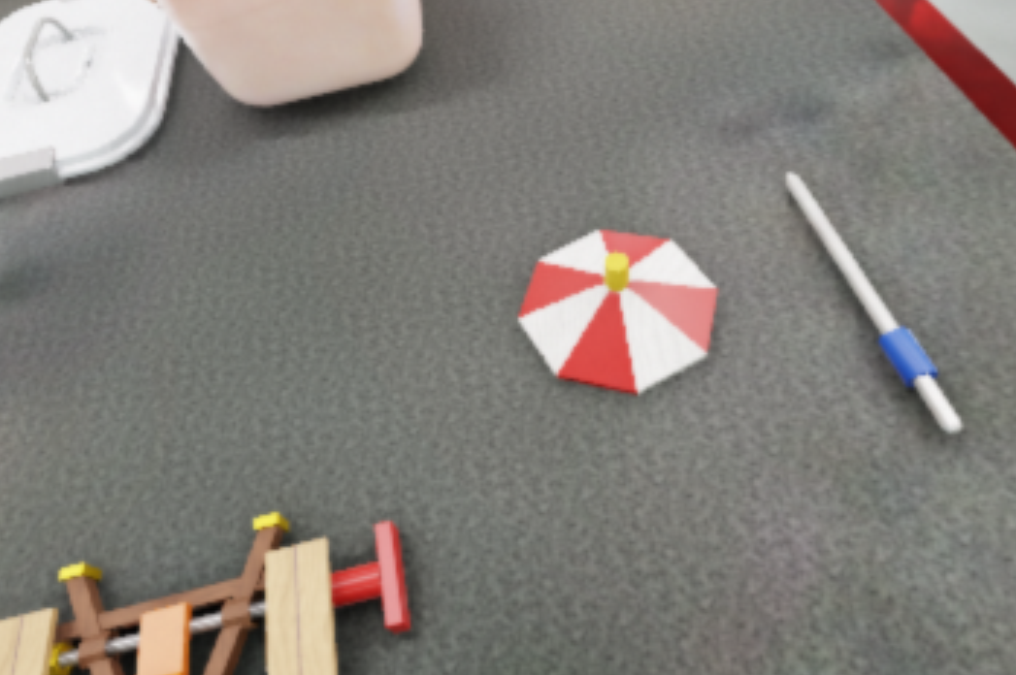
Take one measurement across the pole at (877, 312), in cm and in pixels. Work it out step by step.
True size: about 18.5 cm
Edge pixels: (786, 175), (957, 432)
Size in pixels = sqrt((957 - 786)^2 + (432 - 175)^2) = 309 px
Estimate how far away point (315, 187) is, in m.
0.534
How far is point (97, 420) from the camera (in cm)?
43.8
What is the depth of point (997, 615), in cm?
29.8
